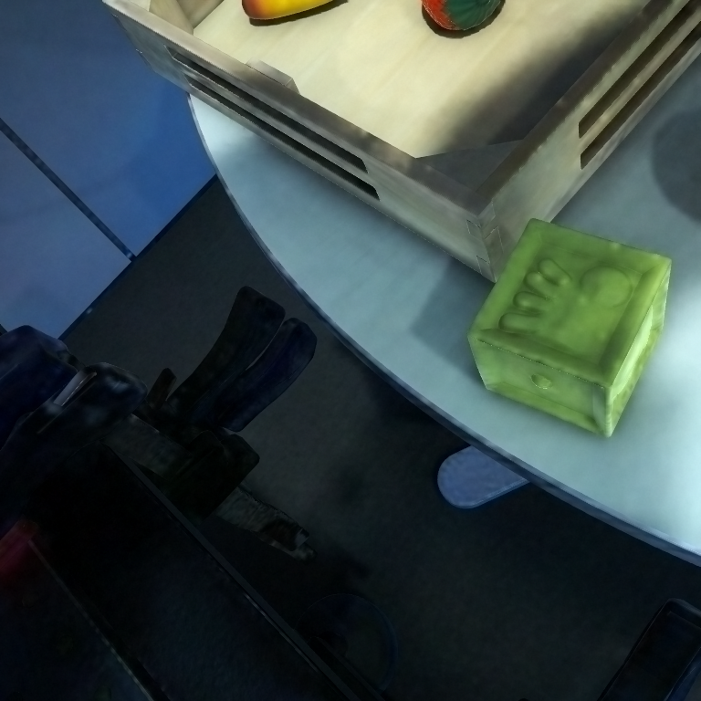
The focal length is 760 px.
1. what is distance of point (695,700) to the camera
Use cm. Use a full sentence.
Seen from the camera, point (695,700) lies at a depth of 87.9 centimeters.
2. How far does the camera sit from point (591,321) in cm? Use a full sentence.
From the viewpoint of this photo, point (591,321) is 26.6 centimeters away.
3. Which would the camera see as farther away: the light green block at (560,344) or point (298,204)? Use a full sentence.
Of the light green block at (560,344) and point (298,204), the one farther from the camera is point (298,204).
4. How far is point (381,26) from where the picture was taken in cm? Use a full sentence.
Point (381,26) has a depth from the camera of 43.2 centimeters.
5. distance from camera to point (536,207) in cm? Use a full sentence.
The distance from the camera to point (536,207) is 32.9 centimeters.
